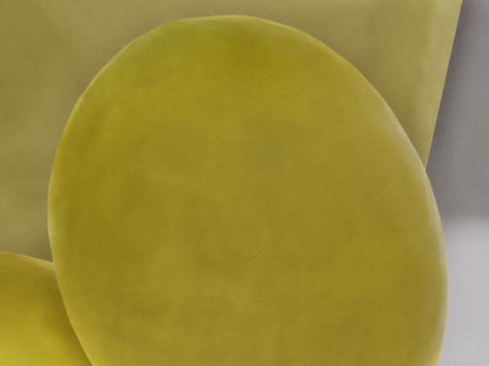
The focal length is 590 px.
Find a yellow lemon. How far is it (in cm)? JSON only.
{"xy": [234, 310], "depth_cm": 6.6}
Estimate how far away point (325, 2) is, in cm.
10.6
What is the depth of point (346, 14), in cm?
10.6
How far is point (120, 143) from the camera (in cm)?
6.9
